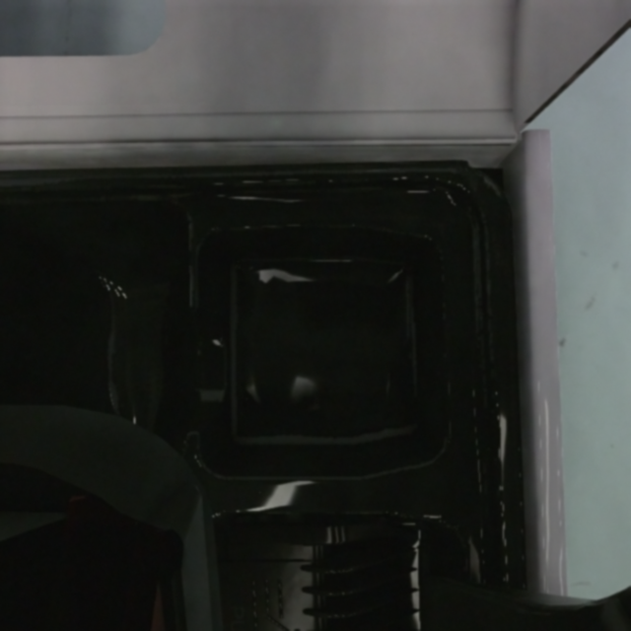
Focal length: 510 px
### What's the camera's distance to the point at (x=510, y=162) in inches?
About 4.3 inches

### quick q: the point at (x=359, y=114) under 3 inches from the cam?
No

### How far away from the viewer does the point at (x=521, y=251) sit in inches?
About 4.1 inches

